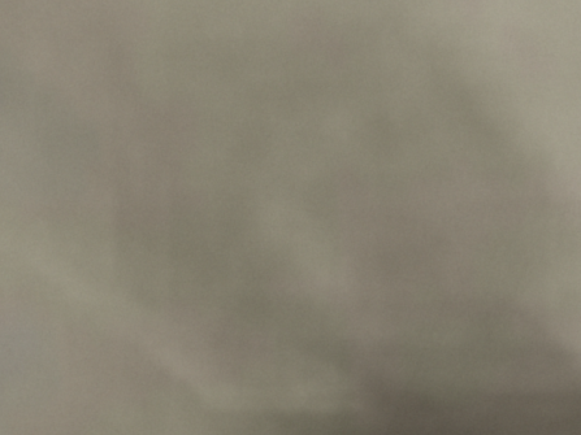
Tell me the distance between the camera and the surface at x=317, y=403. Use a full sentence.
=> The distance between the lens and the surface at x=317, y=403 is 0.190 m.
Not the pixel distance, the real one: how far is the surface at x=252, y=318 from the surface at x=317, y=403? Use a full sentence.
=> The straight-line distance between the surface at x=252, y=318 and the surface at x=317, y=403 is 0.015 m.
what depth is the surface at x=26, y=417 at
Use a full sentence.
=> The surface at x=26, y=417 lies at roughly 0.194 m from the camera.
